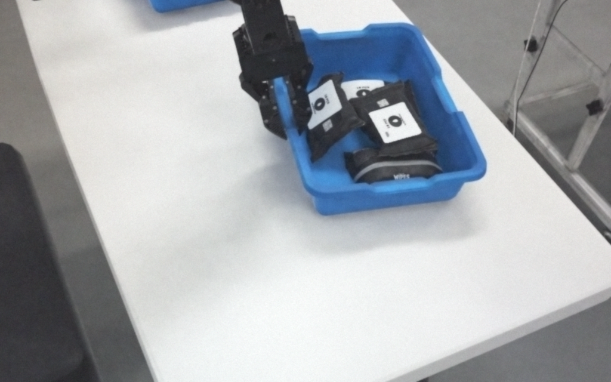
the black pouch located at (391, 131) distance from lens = 1.0 m
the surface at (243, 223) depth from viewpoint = 0.9 m
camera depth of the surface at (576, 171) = 1.9 m
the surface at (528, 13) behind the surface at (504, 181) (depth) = 1.6 m
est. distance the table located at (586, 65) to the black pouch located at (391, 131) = 1.0 m
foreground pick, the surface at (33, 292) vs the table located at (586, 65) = the surface at (33, 292)
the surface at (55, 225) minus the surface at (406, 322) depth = 1.0 m
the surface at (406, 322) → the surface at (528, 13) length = 2.1 m
